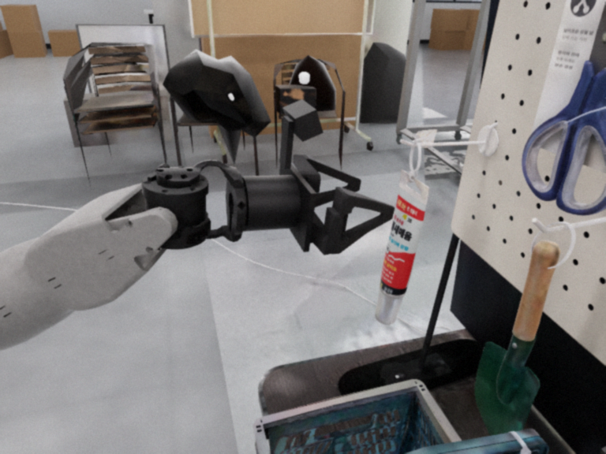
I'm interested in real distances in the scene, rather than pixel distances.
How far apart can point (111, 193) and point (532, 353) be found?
0.60m

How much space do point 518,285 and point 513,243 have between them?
46 mm

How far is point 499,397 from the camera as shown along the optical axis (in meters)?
0.41

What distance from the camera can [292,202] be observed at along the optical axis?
442mm

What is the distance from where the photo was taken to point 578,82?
275mm

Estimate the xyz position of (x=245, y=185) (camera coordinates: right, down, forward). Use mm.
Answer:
(-58, -41, 437)

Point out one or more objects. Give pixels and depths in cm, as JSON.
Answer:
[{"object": "blue basket", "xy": [274, 427], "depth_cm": 46.3}, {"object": "green trowel", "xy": [506, 372], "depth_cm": 39.5}]

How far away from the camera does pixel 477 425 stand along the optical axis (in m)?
0.63

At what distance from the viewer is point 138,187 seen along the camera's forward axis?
1.513 feet

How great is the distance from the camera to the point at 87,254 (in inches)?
16.32

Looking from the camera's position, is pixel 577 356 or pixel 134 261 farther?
pixel 577 356

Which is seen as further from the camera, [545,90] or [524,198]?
[524,198]

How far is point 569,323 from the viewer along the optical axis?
413 mm

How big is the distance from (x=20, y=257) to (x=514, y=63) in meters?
0.54

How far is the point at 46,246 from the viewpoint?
0.42 metres

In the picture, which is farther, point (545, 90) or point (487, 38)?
point (487, 38)

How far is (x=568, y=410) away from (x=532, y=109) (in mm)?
415

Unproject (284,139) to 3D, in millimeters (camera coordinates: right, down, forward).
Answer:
(-18, -86, 433)
